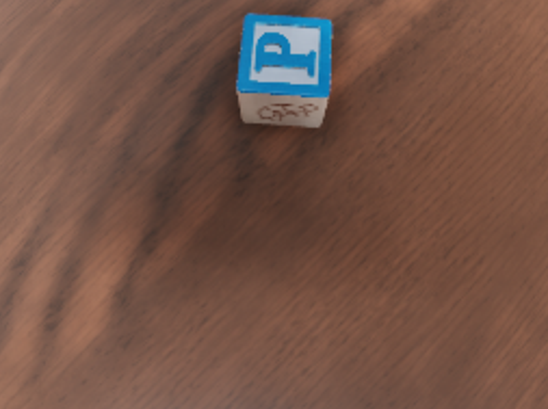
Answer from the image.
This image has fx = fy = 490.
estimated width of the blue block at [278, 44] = 3.0 cm
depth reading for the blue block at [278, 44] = 15.8 cm
